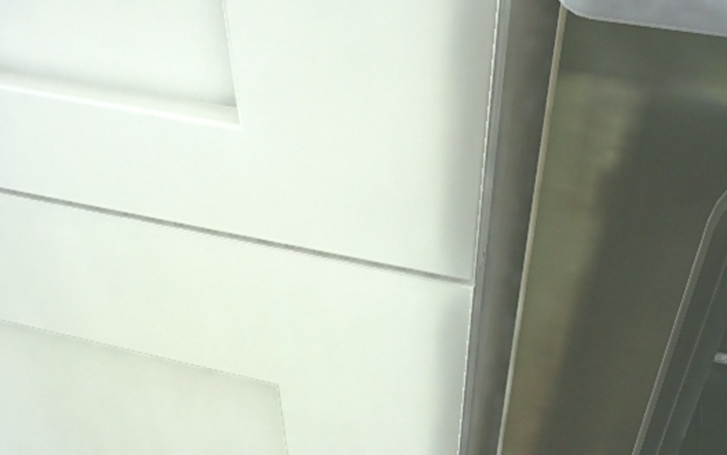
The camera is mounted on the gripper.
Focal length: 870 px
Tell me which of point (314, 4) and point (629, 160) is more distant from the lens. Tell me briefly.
Point (629, 160) is the farther one.
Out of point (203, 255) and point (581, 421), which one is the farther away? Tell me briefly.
Point (581, 421).
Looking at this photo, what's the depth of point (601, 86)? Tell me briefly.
Approximately 22.5 centimeters.
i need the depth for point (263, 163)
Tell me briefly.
The camera is 23.6 centimeters from point (263, 163).
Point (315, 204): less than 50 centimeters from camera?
Yes.
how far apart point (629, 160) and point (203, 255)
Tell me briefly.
Roughly 13.0 centimeters.
